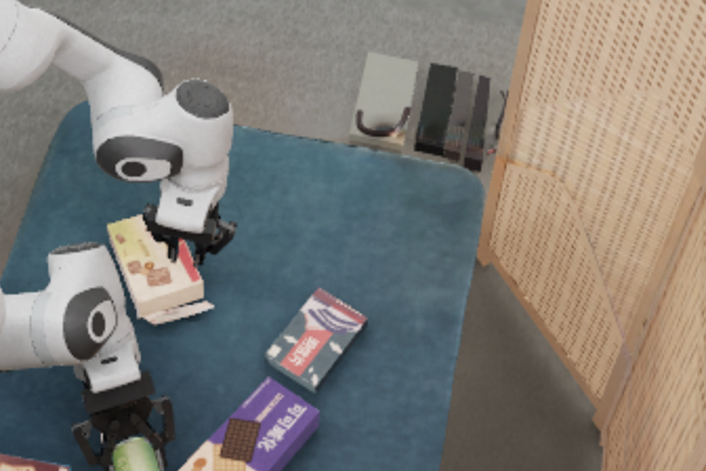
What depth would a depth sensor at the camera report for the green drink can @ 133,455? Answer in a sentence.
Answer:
The green drink can @ 133,455 appears at a camera distance of 2.01 m.
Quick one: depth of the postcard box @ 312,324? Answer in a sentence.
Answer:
Measured from the camera, the postcard box @ 312,324 is 2.24 m away.
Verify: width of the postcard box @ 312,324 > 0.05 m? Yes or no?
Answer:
Yes
